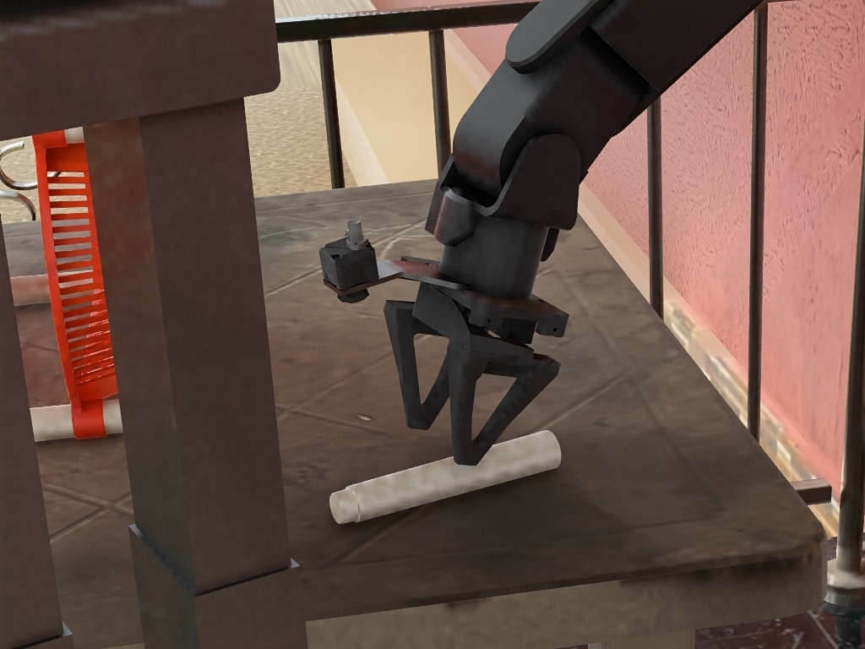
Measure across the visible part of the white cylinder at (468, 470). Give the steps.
True span ~ 15.0 cm
Opposite edges: (331, 509), (559, 446)
Span in pixels = sqrt((559 - 331)**2 + (509 - 446)**2) = 237 px
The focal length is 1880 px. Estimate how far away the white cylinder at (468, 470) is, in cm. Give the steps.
Distance from the camera = focal length * true span / span in pixels = 1880 * 15.0 / 237 = 119.0 cm
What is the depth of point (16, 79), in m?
0.629
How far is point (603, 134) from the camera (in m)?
1.081
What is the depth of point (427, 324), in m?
1.092
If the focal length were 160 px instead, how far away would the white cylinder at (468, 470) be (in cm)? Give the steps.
Distance from the camera = focal length * true span / span in pixels = 160 * 15.0 / 237 = 10.1 cm
